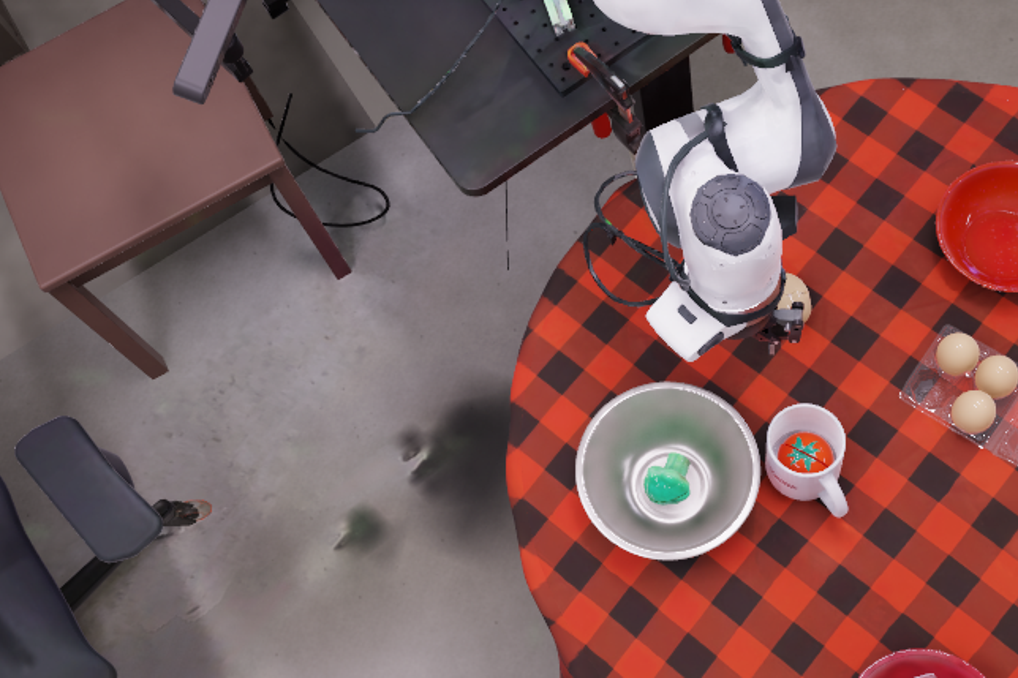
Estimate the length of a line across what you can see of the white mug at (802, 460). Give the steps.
True size ~ 8.5 cm
Endpoints: (765, 461), (842, 459)
Size in pixels = sqrt((842 - 765)**2 + (461 - 459)**2) = 77 px
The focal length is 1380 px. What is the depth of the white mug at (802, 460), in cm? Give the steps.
Distance = focal length * true size / size in pixels = 1380 * 8.5 / 77 = 152.3 cm
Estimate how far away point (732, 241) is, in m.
1.183
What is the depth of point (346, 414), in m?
2.477
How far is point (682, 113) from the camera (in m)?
1.906
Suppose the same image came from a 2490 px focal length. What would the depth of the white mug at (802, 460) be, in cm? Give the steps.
Distance = focal length * true size / size in pixels = 2490 * 8.5 / 77 = 274.9 cm
